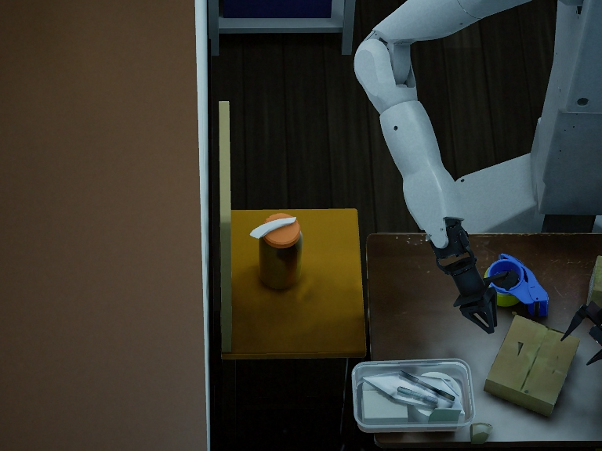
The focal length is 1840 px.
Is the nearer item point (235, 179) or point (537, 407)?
point (537, 407)

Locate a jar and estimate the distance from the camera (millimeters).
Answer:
(288, 255), 4415 millimeters

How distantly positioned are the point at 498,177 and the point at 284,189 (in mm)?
738

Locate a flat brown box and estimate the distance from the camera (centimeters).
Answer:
(524, 358), 403.2 centimeters

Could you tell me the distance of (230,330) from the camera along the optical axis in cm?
435.9

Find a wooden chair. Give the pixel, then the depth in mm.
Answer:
(330, 261), 4590 mm

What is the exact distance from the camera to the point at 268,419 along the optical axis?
485.0cm

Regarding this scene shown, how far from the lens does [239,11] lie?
547.8 centimetres

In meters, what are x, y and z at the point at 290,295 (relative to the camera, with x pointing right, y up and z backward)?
(-0.026, -0.172, -4.528)

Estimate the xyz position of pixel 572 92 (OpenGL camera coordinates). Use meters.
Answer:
(0.573, 0.282, -3.890)

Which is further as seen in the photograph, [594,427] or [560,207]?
[560,207]

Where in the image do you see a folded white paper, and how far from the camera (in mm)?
(384,385), 3969 mm

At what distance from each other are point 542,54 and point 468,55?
0.225 metres

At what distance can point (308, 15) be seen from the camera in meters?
5.499

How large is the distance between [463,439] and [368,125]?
1.646 meters

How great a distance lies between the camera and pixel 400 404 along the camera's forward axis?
395.6 centimetres

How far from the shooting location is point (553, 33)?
5.652m

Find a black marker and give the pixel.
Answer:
[401,374]

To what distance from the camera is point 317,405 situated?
4674mm

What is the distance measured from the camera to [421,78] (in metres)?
5.533

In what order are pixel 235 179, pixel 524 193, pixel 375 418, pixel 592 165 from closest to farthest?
1. pixel 375 418
2. pixel 592 165
3. pixel 524 193
4. pixel 235 179

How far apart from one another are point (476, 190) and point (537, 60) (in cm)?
90.6
